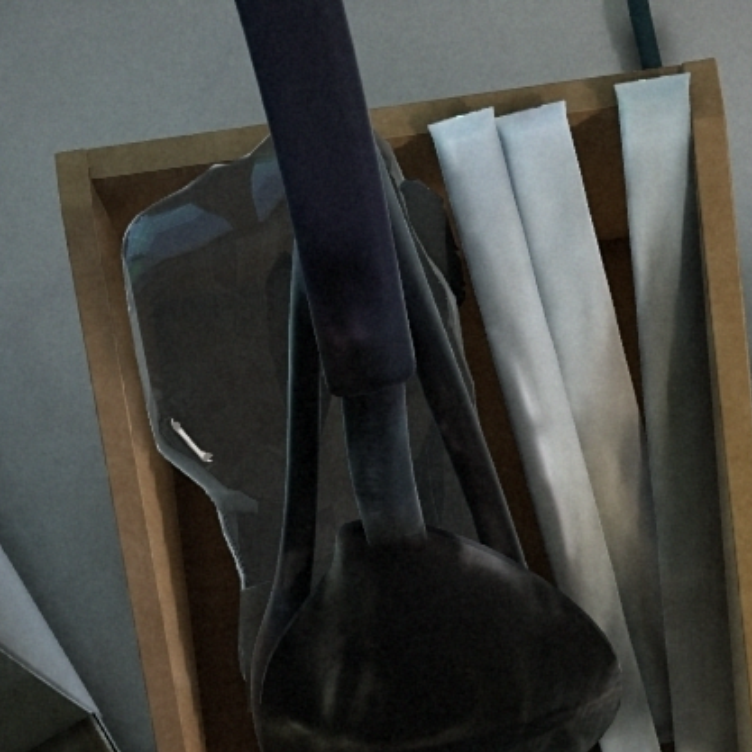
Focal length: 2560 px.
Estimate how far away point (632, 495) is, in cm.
69.5
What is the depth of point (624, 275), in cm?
76.8
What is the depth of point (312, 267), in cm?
56.2
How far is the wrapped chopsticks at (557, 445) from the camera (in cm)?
68.3
